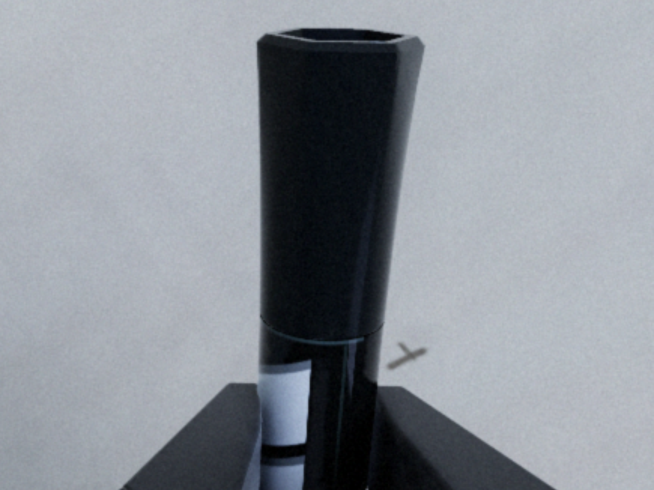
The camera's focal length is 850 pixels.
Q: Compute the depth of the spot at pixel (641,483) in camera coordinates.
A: Approx. 8 in
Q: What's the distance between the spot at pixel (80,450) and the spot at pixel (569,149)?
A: Approx. 6 in
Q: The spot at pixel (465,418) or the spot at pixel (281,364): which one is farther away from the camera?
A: The spot at pixel (465,418)
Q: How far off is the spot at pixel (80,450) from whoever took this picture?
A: Approx. 10 in
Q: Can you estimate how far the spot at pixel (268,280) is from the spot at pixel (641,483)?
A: Approx. 6 in
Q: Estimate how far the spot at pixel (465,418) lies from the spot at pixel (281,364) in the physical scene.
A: Approx. 5 in
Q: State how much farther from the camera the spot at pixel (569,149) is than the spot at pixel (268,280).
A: Approx. 4 in
